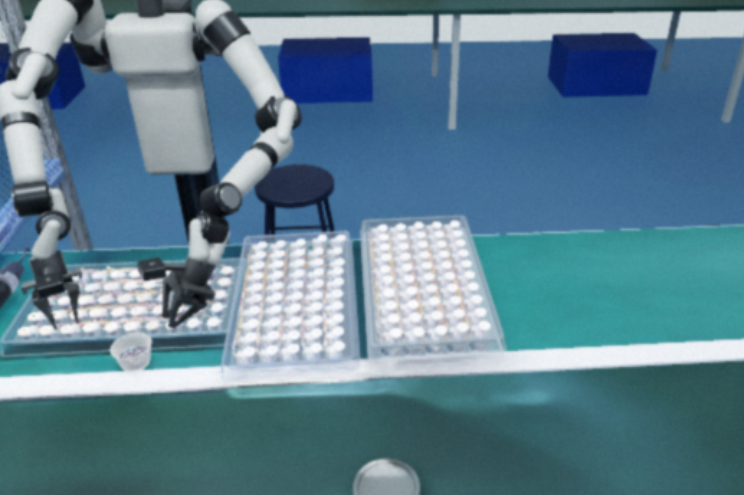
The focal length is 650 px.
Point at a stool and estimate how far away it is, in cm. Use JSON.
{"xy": [288, 190], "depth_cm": 241.9}
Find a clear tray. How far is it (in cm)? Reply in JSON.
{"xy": [403, 348], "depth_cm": 119.4}
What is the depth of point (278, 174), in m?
2.523
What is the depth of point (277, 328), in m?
1.298
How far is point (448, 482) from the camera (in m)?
1.026
